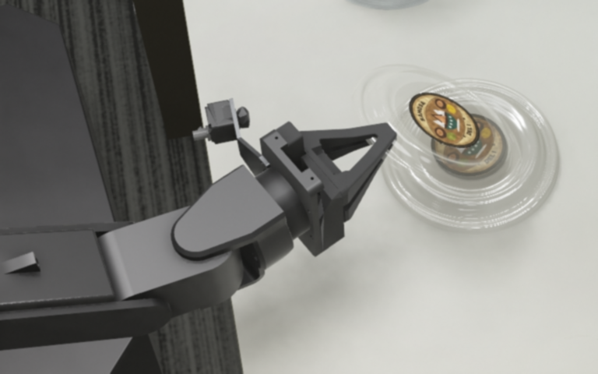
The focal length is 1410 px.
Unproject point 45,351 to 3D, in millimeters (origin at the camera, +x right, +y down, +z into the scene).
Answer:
(-308, 199, 1710)

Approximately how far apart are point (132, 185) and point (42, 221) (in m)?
0.312

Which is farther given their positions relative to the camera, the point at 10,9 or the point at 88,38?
the point at 88,38

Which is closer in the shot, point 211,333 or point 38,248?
point 38,248

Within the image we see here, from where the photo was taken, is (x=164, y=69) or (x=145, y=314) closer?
(x=145, y=314)

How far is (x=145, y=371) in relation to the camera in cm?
180.1

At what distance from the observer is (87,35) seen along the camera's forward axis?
2.248 meters

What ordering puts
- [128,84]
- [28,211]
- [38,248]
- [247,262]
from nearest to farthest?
[38,248] < [247,262] < [28,211] < [128,84]

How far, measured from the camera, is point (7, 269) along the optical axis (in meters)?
0.982

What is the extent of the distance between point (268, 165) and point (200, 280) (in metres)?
0.106

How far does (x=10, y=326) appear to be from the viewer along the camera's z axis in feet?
3.207

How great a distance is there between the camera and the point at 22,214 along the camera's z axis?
1.810m

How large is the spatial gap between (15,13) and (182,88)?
10.16 inches

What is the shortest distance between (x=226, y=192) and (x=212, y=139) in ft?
0.283

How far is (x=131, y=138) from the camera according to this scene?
84.39 inches

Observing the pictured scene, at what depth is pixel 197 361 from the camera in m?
1.949

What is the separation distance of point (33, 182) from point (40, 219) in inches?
2.26

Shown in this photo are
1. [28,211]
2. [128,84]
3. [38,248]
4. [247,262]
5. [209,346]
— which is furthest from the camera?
[128,84]

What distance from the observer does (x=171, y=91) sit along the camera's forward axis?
203.3 centimetres

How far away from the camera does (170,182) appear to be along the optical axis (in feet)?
6.887

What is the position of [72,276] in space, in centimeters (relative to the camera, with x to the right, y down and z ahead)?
(-16.2, 6.4, 100.1)

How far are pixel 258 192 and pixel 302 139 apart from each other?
0.177 feet

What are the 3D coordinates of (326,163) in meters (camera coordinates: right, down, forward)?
(0.021, -0.018, 1.080)
